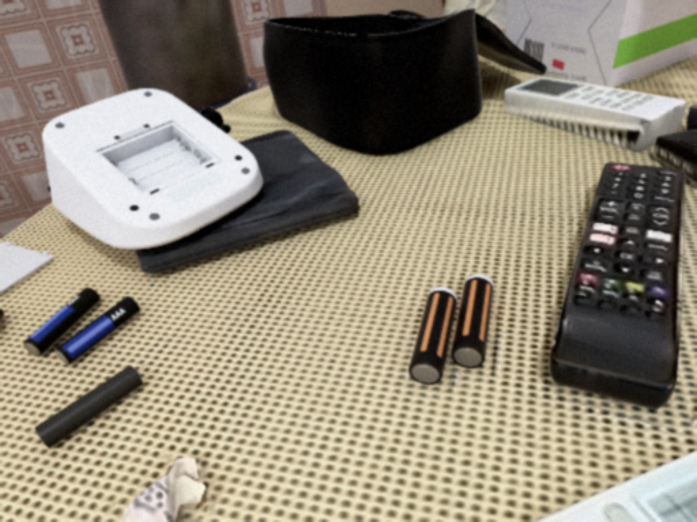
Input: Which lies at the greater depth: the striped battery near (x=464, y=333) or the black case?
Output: black case
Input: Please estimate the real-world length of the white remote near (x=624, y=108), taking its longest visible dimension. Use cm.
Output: 12.9
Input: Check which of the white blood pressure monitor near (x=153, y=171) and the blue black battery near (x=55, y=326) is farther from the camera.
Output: white blood pressure monitor
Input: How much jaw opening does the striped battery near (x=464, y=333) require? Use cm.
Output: 1.4
